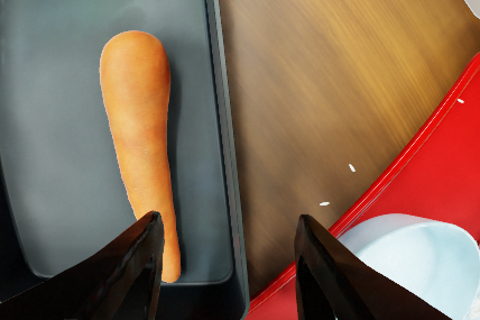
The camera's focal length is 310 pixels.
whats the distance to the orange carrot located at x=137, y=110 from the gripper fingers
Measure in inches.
About 3.1 in
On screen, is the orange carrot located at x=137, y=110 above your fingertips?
Yes
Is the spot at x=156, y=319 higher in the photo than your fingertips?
No
